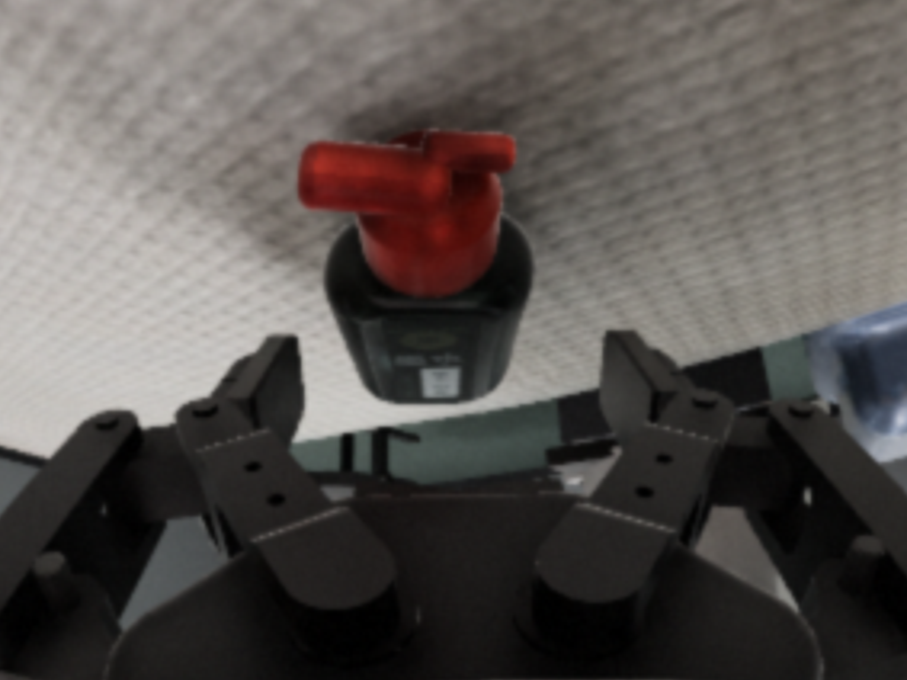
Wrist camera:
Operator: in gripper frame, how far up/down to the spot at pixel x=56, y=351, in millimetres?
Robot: 28 down
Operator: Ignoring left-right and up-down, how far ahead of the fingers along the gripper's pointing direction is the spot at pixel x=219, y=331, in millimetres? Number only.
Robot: 55
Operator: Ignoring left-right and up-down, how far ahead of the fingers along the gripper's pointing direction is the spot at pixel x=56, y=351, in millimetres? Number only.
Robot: 69
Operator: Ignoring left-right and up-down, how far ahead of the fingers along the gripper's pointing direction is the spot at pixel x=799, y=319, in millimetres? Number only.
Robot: 49
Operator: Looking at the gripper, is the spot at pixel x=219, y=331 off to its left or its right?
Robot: left
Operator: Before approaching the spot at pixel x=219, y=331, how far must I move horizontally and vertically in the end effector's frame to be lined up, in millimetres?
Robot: 83 left, then 13 down
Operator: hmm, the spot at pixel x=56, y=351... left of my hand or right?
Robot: left
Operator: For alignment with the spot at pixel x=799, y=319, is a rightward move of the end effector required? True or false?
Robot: True
